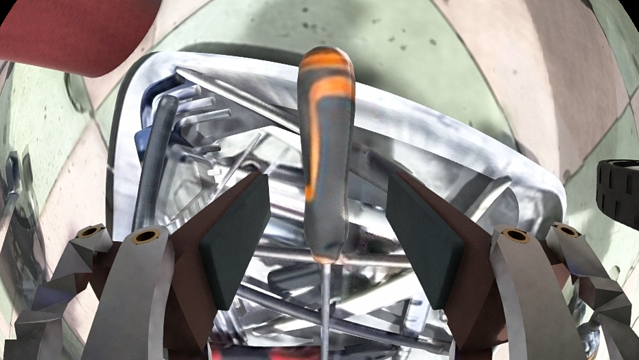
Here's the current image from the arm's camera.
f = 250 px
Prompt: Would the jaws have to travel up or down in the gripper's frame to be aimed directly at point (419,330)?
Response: It's down in the gripper's frame.

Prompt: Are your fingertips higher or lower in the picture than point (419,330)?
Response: In the picture, the fingertips appear higher than point (419,330).

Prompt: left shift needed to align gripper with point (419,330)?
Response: No.

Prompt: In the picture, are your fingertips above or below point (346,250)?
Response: The fingertips appear above point (346,250) in the picture.

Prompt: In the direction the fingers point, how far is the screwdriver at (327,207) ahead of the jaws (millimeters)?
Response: Still 6 millimeters.

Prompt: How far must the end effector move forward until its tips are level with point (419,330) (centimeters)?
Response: Still 2.1 centimeters.

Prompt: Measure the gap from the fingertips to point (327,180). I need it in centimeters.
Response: The fingertips are 0.8 centimeters from point (327,180).

